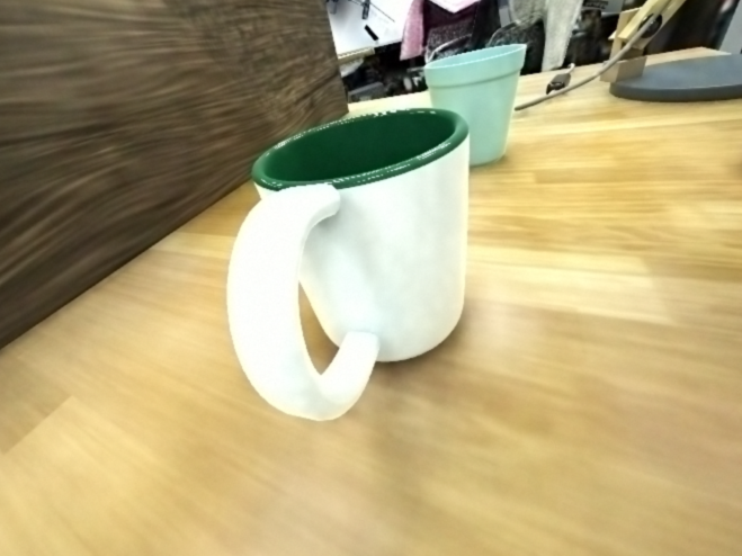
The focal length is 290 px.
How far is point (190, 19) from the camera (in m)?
0.281
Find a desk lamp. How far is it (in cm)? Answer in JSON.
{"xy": [709, 80], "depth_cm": 26.8}
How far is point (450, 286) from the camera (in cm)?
10.1
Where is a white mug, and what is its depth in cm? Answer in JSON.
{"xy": [371, 206], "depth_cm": 7.2}
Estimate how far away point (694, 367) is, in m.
0.095
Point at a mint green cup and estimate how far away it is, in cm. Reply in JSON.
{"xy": [489, 102], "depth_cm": 21.6}
